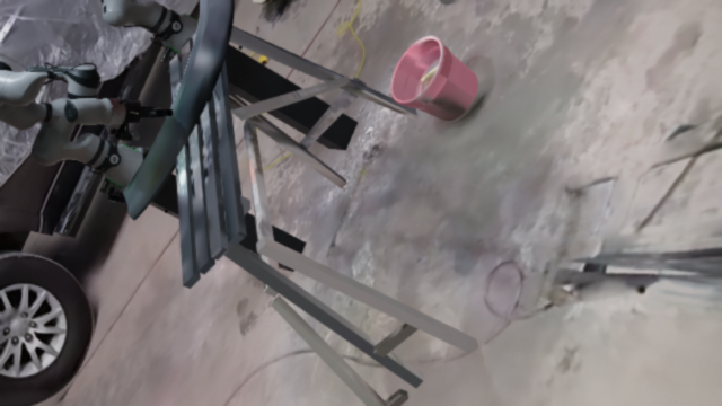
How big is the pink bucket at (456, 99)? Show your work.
Actual size ≈ 33.0 cm
Opposite edges: (402, 55), (462, 114)
Size in pixels = sqrt((462 - 402)^2 + (114 - 55)^2) = 84 px
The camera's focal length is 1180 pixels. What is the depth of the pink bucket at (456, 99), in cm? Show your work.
Depth = focal length * actual size / size in pixels = 1180 * 33.0 / 84 = 463.6 cm
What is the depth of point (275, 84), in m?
4.776
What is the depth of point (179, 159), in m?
3.928
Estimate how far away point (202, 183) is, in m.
3.731
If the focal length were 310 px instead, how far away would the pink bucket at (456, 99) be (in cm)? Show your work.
Depth = focal length * actual size / size in pixels = 310 * 33.0 / 84 = 121.8 cm
